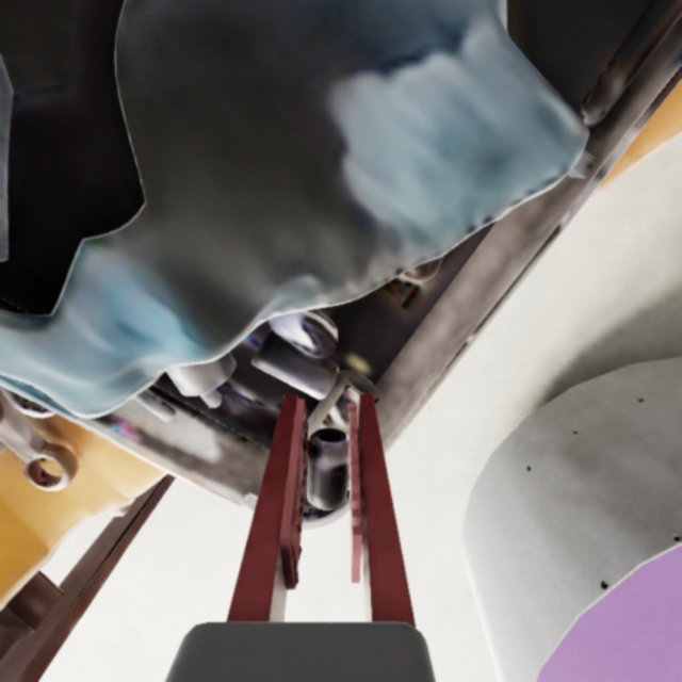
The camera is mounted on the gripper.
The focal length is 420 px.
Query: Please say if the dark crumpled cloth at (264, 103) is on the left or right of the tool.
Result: left
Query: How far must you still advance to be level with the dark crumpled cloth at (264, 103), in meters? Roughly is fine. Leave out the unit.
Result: 0.08
